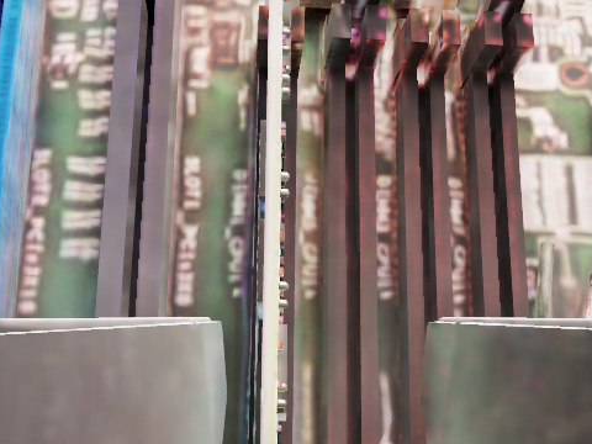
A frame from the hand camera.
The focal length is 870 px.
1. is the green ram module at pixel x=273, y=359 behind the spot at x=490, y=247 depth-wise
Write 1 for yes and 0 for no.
0
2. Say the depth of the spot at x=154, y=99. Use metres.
Approximately 0.114 metres.
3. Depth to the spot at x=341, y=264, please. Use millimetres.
Maybe 114 millimetres.
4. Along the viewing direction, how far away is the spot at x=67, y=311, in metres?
Roughly 0.116 metres.
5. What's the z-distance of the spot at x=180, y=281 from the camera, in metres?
Close to 0.118 metres.
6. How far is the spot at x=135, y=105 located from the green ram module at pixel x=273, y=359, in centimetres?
~4.7 centimetres
